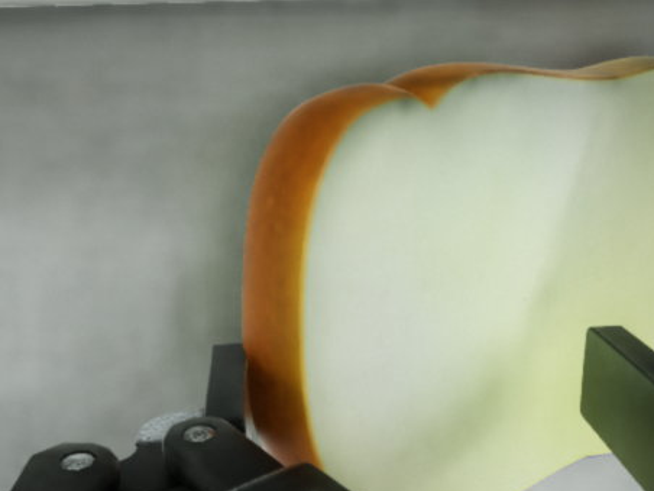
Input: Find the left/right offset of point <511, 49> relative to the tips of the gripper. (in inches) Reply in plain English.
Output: Compared with the fingertips, point <511, 49> sits off to the side by 1.2 in right.
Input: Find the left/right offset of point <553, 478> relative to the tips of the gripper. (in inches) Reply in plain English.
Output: Compared with the fingertips, point <553, 478> sits off to the side by 2.3 in right.
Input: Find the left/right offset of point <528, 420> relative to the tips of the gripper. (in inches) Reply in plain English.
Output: Compared with the fingertips, point <528, 420> sits off to the side by 1.3 in right.
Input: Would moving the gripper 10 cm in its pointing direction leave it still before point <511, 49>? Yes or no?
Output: no
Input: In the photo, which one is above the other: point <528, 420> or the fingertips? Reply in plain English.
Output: In the photo, the fingertips are above point <528, 420>.
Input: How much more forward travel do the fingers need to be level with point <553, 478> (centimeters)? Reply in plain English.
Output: Measured along the approach axis, the fingertips are short of point <553, 478> by 4.8 cm.
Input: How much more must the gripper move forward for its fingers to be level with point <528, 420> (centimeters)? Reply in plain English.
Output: The forward offset of point <528, 420> from the gripper's fingertips along the approach axis is 0.7 cm.
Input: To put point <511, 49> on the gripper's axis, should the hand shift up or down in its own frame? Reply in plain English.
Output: To aim directly at point <511, 49>, the end effector must shift, in its own frame, up.
